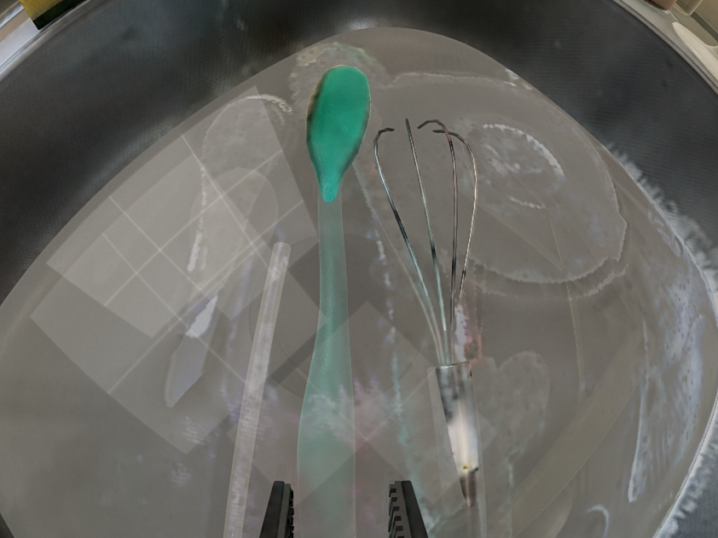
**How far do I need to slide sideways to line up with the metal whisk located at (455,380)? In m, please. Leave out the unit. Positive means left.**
-0.040

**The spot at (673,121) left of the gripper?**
No

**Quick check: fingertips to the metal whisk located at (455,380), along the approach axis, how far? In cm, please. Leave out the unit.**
0.9

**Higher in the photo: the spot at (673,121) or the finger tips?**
The spot at (673,121)

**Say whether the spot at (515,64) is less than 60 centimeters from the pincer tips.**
Yes

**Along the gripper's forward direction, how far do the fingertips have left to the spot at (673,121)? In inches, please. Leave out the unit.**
1.6

